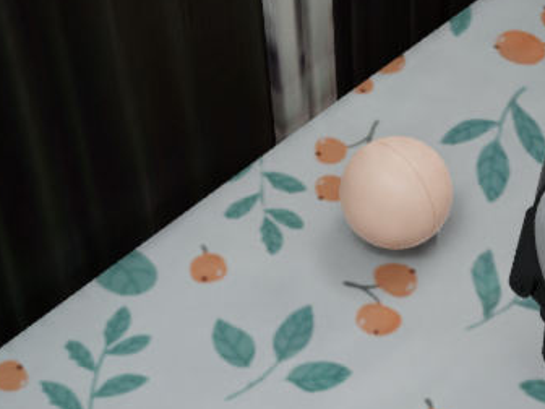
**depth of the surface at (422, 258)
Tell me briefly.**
Somewhere near 1096 mm.

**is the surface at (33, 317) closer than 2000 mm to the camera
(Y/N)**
Y

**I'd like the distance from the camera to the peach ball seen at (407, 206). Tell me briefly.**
Maybe 1062 mm.

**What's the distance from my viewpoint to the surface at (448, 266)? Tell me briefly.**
Its depth is about 1091 mm.

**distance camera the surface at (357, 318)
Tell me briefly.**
It's 1071 mm away.

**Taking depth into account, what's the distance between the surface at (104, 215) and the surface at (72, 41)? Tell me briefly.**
Around 136 mm, point to point.

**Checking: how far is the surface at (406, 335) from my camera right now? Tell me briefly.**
Estimated at 1061 mm.

